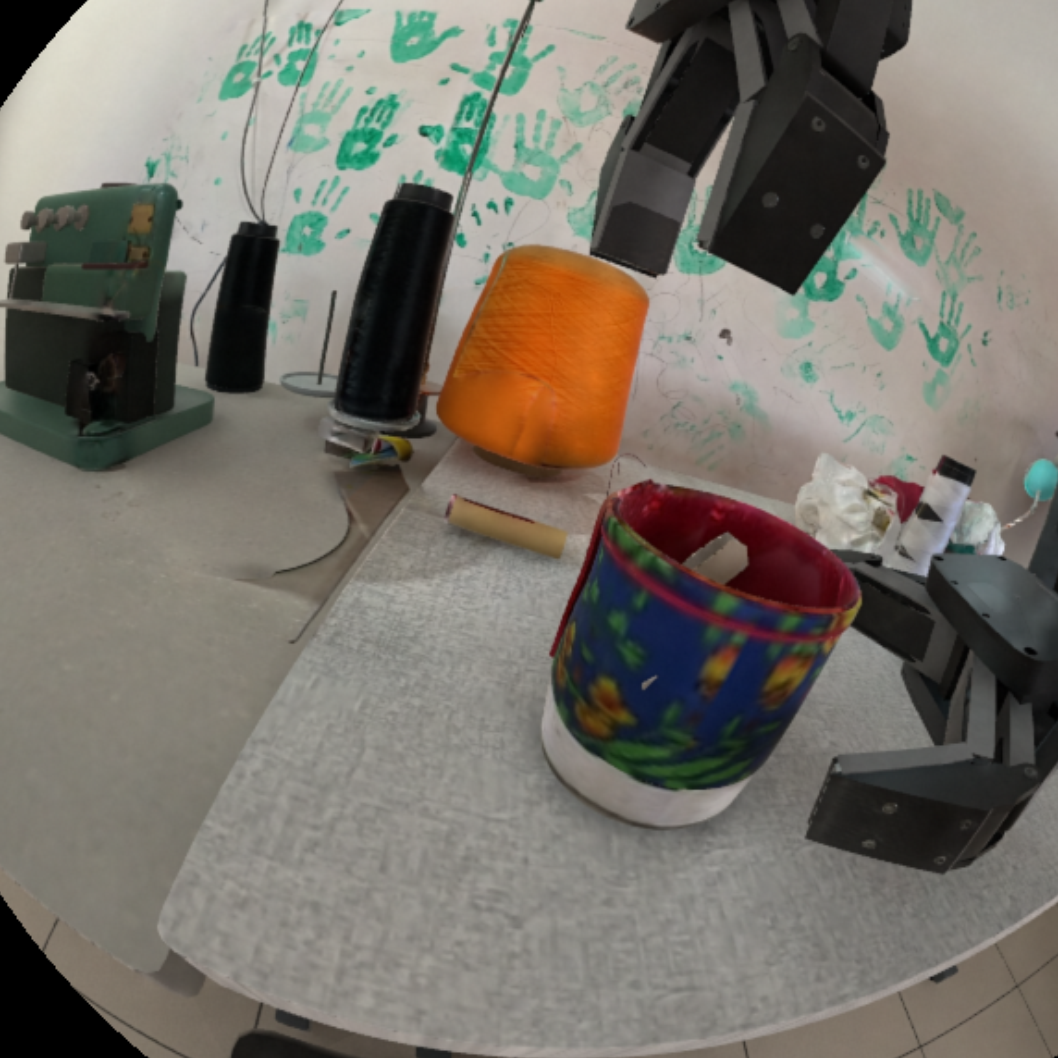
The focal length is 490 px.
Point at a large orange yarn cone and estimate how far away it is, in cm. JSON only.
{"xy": [563, 372], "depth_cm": 35.2}
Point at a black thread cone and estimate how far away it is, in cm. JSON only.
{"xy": [248, 285], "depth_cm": 39.3}
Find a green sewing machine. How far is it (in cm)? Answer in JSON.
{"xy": [100, 332], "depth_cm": 20.9}
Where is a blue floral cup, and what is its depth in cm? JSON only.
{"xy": [685, 740], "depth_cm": 11.6}
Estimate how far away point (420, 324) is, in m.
0.342
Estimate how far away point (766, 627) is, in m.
0.104
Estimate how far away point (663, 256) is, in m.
0.151
